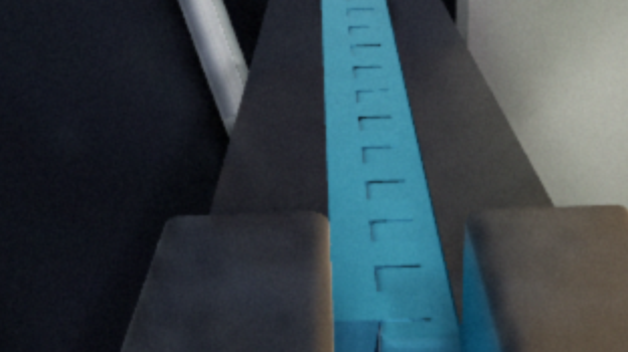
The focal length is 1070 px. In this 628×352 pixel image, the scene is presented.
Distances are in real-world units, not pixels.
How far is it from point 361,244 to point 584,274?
0.015 m

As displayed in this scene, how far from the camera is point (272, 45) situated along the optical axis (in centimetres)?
6.9

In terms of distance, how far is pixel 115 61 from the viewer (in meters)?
0.107

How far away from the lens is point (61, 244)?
0.359 ft

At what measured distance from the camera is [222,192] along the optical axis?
5.1 centimetres

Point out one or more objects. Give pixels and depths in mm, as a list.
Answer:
- white charger cable (210, 5): 99 mm

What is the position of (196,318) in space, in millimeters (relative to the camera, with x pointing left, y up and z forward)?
(4, -4, 32)

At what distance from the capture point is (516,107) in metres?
0.084

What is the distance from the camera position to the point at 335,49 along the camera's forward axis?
2.74 inches

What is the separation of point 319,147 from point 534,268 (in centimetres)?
2.2

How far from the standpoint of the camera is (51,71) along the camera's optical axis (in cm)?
10.8

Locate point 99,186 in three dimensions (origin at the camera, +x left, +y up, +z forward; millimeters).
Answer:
(22, -1, 108)

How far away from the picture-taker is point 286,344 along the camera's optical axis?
31 millimetres
